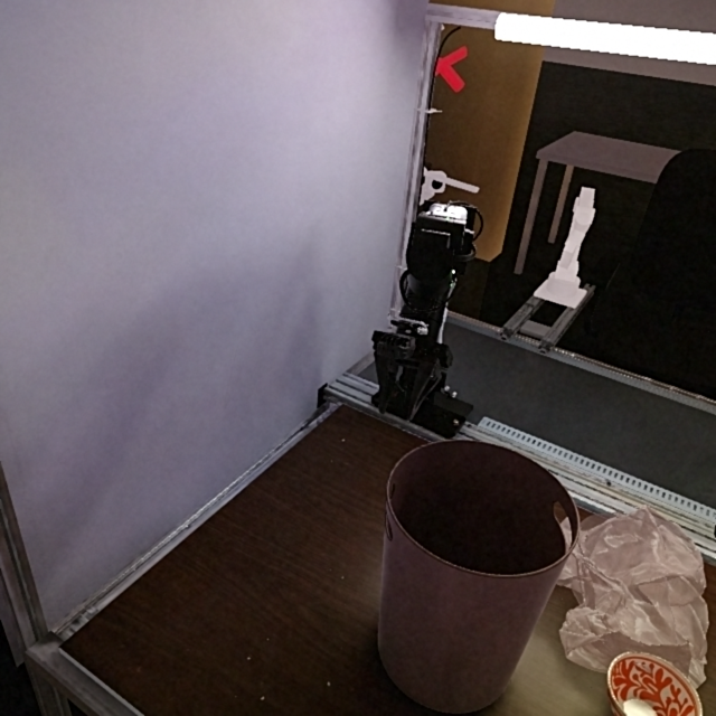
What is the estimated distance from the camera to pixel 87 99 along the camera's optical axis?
0.690 m

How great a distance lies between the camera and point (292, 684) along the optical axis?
0.830 m

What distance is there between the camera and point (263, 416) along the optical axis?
1238mm

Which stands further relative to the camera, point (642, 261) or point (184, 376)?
point (642, 261)

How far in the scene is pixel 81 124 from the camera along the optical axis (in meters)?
0.694

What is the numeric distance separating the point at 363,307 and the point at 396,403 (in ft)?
0.796

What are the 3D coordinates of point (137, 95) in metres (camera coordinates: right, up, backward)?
(-0.259, 0.308, -0.742)

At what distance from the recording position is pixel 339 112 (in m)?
1.106

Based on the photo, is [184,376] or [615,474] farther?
[615,474]

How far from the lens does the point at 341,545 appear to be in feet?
3.399

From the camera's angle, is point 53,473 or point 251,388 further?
point 251,388

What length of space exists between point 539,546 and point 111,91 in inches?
29.86

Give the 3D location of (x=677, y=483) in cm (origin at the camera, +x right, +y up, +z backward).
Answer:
(62.4, -24.6, -123.4)

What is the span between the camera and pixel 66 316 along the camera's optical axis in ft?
2.504

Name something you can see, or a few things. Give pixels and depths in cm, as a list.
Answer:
- trash bin (491, 555): 90.6 cm

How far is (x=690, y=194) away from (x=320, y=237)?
1.724 m

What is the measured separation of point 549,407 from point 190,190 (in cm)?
92.7

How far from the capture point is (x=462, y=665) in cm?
74.5
